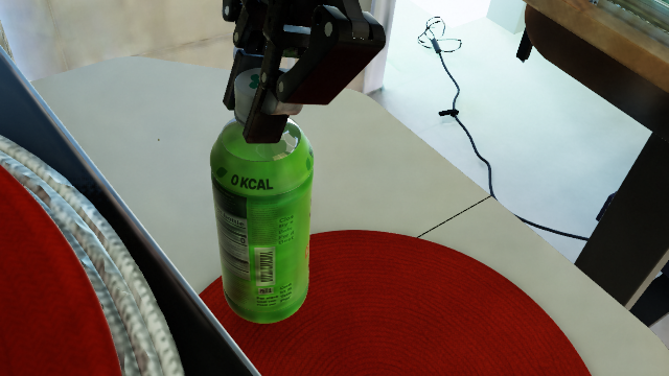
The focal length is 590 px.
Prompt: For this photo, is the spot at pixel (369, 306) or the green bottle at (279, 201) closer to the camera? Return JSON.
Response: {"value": "green bottle at (279, 201)"}

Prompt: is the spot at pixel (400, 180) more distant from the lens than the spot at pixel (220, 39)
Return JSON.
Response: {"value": false}

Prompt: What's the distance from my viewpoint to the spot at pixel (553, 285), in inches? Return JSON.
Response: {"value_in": 22.2}

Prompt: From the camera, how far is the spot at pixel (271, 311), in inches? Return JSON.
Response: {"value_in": 17.3}

